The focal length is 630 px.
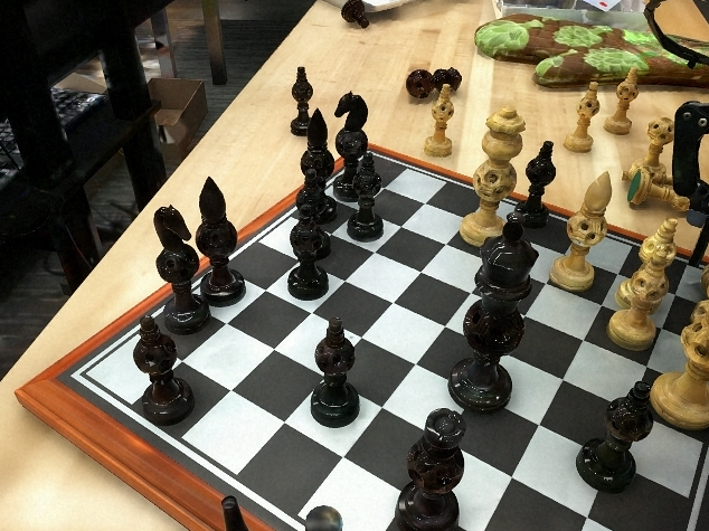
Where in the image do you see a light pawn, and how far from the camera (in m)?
[440,107], 0.593 m

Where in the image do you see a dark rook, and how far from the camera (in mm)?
(432,451), 264 mm

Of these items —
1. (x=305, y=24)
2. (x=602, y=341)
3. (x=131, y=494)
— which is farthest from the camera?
(x=305, y=24)

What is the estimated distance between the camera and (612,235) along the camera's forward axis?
491mm

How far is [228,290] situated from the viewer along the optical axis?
16.49 inches

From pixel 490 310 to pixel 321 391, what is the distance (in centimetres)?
10.5

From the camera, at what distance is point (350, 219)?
48.5cm

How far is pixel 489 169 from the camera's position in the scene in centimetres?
44.2

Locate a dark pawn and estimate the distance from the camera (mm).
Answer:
(598, 463), 320 mm

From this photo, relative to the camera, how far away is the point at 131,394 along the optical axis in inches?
14.30

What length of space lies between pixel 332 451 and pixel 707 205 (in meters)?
0.287

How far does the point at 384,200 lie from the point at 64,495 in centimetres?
31.4

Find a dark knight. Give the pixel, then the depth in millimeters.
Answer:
(169, 264), 378 millimeters

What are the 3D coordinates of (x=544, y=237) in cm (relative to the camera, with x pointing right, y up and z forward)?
(14.7, 2.2, 48.8)

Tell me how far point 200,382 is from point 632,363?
0.863 ft

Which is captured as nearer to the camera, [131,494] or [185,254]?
[131,494]

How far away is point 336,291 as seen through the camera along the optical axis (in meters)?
0.436

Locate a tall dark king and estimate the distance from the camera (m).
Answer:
[498,303], 0.312 m

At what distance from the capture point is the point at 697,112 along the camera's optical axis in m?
0.395

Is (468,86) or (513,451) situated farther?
(468,86)

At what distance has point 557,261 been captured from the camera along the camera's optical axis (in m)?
0.450

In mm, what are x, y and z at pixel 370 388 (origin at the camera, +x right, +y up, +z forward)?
(10, -72, 371)
